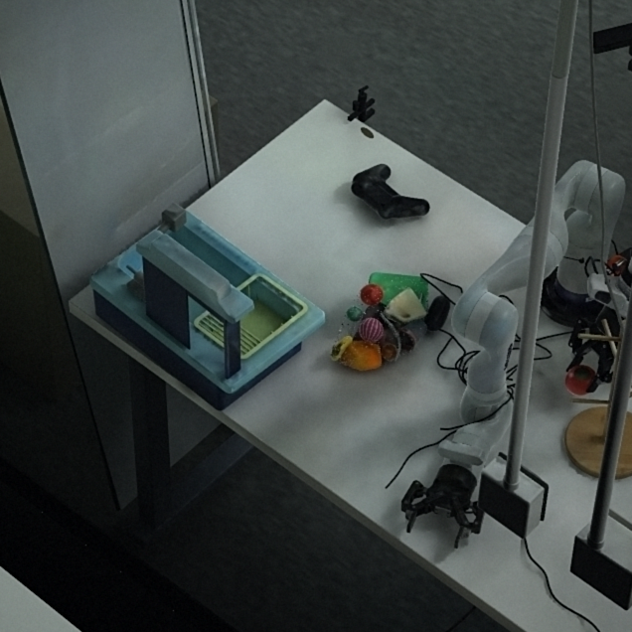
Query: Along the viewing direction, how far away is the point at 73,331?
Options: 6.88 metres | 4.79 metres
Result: 4.79 metres
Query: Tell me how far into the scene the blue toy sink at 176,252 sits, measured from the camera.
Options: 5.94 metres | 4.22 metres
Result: 4.22 metres
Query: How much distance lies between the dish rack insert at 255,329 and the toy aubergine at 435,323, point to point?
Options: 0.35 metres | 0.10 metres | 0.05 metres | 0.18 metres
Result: 0.35 metres
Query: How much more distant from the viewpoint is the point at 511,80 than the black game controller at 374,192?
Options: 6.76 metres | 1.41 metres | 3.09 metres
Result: 1.41 metres
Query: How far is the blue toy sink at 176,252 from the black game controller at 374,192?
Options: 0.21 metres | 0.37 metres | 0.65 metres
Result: 0.65 metres
